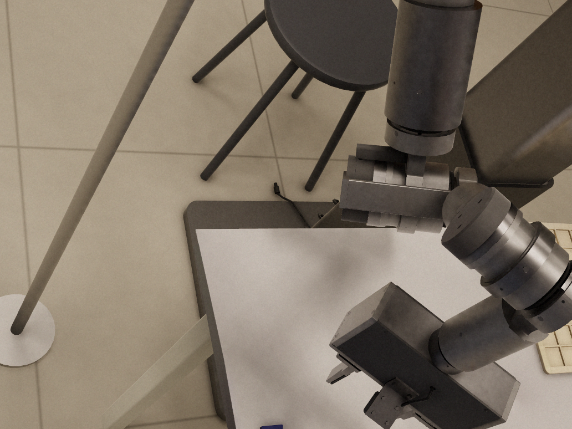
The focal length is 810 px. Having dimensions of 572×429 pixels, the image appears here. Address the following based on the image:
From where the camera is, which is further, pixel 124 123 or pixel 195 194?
pixel 195 194

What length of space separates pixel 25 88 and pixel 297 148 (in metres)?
0.653

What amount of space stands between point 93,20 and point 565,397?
4.541 feet

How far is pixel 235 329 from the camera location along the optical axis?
0.901 meters

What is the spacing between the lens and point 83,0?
1.940 metres

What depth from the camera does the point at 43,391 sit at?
1.513m

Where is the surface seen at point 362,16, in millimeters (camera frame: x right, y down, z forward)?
(154, -399, 1636)

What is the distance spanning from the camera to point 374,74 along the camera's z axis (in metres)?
1.579

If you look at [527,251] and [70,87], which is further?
[70,87]

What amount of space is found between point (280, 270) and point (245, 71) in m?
1.185

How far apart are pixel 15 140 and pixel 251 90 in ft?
1.975

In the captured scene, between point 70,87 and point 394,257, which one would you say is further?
point 70,87

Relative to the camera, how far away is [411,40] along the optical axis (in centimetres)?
78.7

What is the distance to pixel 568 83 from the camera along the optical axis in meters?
1.034

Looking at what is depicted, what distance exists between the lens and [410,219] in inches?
34.14

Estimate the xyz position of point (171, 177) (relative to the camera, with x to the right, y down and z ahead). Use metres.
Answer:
(-0.257, -0.084, 1.831)

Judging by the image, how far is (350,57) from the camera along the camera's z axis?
61.83 inches
